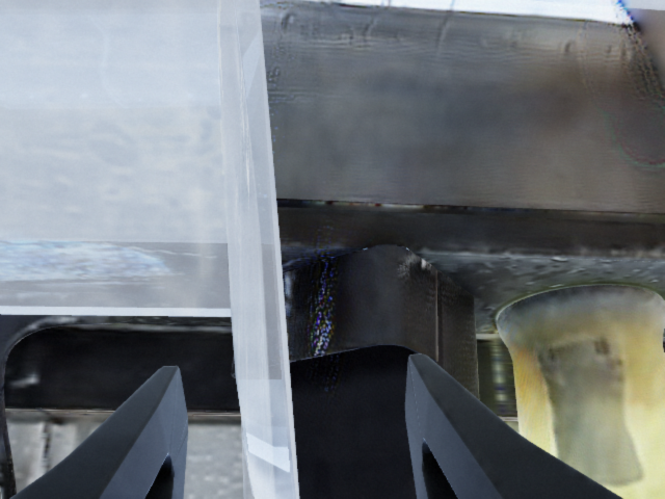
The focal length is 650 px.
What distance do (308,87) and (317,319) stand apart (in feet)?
0.376

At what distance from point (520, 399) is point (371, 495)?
0.337 ft

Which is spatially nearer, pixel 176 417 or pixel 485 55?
pixel 176 417

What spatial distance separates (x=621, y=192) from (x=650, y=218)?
1.8cm

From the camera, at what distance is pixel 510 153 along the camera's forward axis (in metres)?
0.312

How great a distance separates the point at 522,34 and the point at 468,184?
0.091 meters

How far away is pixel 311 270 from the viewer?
0.292m

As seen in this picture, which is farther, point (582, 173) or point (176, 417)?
point (582, 173)

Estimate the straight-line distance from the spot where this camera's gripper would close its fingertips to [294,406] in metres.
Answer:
0.207

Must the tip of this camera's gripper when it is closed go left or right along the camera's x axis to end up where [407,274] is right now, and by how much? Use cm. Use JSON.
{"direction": "right", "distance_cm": 3.8}

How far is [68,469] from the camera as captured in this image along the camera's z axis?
0.074 m

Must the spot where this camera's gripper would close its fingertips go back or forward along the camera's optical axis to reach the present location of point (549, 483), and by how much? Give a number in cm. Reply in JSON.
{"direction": "back", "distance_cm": 4.6}

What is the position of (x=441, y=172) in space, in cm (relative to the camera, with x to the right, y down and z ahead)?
(5.1, -3.6, 30.5)

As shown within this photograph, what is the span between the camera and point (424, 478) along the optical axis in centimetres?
10.2

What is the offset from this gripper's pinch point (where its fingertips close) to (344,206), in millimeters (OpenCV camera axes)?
(12, -44, 182)

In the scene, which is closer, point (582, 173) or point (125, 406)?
point (125, 406)

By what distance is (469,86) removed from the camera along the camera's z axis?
1.065 ft

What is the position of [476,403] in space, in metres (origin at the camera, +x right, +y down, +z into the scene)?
(0.020, 0.021, 0.089)

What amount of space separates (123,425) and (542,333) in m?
0.273

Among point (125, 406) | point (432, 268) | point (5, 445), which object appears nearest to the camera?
point (125, 406)

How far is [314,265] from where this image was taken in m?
0.292

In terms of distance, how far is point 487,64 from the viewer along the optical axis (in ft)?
1.084

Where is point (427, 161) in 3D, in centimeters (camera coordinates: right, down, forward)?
(4.5, -4.1, 30.6)

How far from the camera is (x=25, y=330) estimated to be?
314 mm

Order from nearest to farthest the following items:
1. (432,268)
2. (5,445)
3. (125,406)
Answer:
(125,406) → (432,268) → (5,445)

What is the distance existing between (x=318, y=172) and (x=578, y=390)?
0.519ft

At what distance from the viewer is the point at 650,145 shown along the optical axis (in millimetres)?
321
